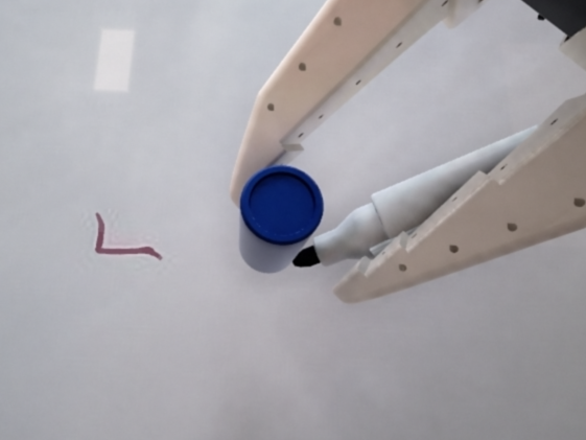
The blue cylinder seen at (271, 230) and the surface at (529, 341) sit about 111 mm from each other.
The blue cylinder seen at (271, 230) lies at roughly 78 mm from the camera.
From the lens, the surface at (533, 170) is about 71 mm away.
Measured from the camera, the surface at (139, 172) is 141 mm away.
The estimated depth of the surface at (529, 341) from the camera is 141 mm.
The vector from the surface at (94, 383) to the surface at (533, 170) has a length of 130 mm.
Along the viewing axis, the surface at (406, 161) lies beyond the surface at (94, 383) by 31 mm.
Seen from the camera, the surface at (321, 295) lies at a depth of 137 mm.
